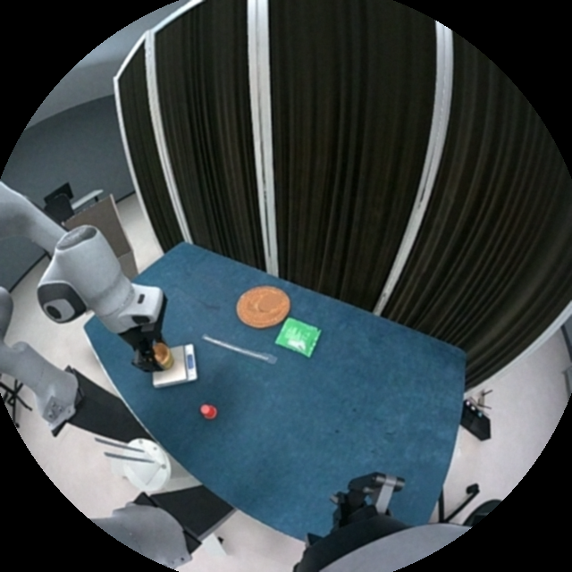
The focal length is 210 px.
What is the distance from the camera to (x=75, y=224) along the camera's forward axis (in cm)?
96.5

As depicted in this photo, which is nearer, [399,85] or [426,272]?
[399,85]

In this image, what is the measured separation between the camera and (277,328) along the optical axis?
55.6 centimetres

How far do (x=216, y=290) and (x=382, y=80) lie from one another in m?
0.772

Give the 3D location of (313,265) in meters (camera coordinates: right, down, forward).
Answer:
(0.098, -0.072, 0.747)

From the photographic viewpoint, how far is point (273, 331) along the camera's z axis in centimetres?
55.0

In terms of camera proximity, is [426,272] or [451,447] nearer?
[451,447]

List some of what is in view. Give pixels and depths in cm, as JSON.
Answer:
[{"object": "green packet", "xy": [298, 339], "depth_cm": 52.5}, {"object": "plastic wrapped straw", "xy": [265, 356], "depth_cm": 49.2}, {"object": "woven round coaster", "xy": [262, 306], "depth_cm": 60.4}]

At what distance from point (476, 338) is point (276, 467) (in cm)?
62.0

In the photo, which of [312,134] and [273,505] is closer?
[273,505]

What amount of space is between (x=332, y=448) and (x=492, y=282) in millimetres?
543

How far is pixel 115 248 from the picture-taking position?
1266 millimetres

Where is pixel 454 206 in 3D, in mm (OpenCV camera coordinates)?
(430, -202, 389)

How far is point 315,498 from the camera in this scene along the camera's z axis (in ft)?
0.837

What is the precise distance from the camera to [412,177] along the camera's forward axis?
44.6 centimetres

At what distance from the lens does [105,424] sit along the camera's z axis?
42.7cm

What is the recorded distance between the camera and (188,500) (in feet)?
0.982

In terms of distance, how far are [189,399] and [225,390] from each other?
0.310 ft
